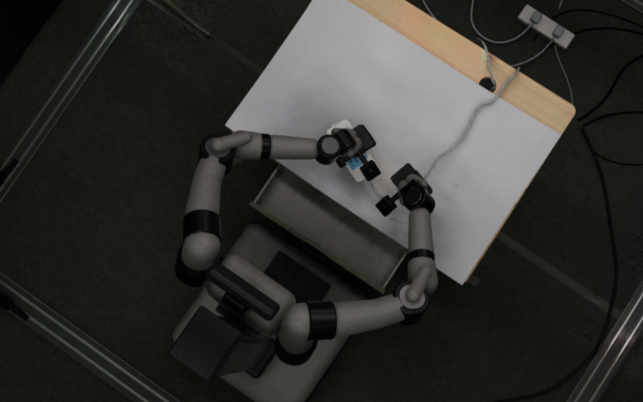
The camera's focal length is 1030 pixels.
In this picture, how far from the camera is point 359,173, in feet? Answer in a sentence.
The camera's distance to point 359,173 comes out to 9 feet.
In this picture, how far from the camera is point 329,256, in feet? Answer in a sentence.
The camera's distance to point 329,256 comes out to 9 feet.
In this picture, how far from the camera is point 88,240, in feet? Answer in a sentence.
The camera's distance to point 88,240 comes out to 12 feet.
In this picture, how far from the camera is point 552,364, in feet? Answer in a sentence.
The camera's distance to point 552,364 comes out to 11 feet.
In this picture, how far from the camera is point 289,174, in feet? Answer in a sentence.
The camera's distance to point 289,174 comes out to 10 feet.
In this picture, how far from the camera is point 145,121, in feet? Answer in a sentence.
The camera's distance to point 145,121 comes out to 12 feet.
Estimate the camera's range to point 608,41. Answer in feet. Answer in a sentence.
The camera's distance to point 608,41 comes out to 12 feet.
